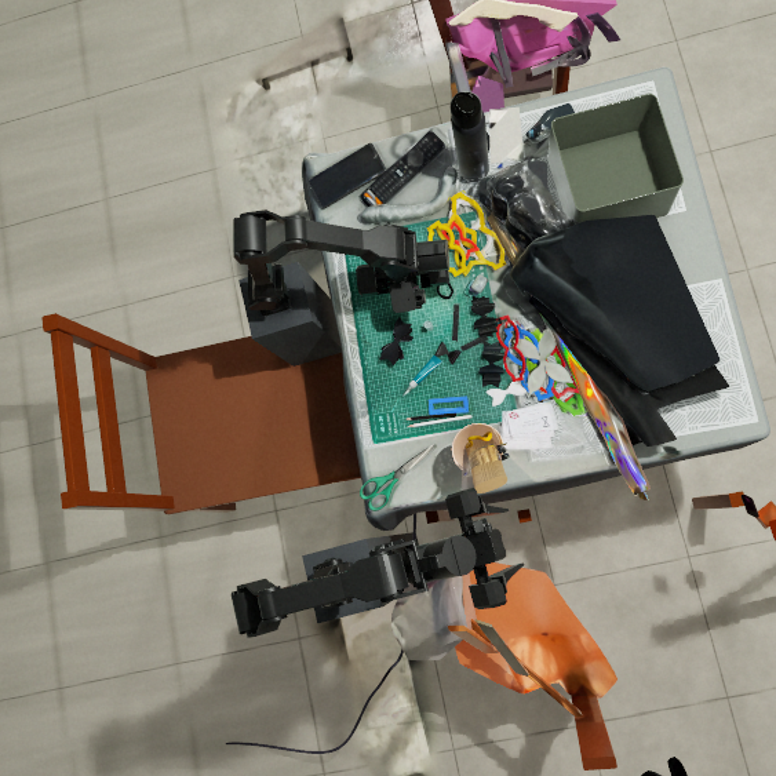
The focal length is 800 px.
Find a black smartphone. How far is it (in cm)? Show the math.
Location: (337, 178)
Edges: (314, 195), (380, 156)
Span in the image = sqrt((380 - 314)^2 + (195 - 156)^2) = 77 px
Real span ≈ 16.7 cm
Distance from the camera = focal length * real span / span in the image = 800 * 16.7 / 77 = 173.5 cm
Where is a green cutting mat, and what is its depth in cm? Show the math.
Location: (392, 405)
Edges: (358, 350), (478, 331)
Span in the image = sqrt((478 - 358)^2 + (350 - 331)^2) = 121 px
Real span ≈ 25.7 cm
Distance from the camera = focal length * real span / span in the image = 800 * 25.7 / 121 = 169.9 cm
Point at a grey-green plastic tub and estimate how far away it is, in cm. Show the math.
Location: (611, 171)
Edges: (554, 182), (673, 149)
Span in the image = sqrt((673 - 554)^2 + (182 - 149)^2) = 123 px
Real span ≈ 24.1 cm
Distance from the camera = focal length * real span / span in the image = 800 * 24.1 / 123 = 156.7 cm
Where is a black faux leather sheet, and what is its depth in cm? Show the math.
Location: (596, 268)
Edges: (568, 227), (692, 396)
Span in the image = sqrt((692 - 568)^2 + (396 - 227)^2) = 210 px
Real span ≈ 40.8 cm
Distance from the camera = focal length * real span / span in the image = 800 * 40.8 / 210 = 155.4 cm
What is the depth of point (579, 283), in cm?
157.0
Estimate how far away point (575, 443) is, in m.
1.618
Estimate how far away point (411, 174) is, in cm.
174.4
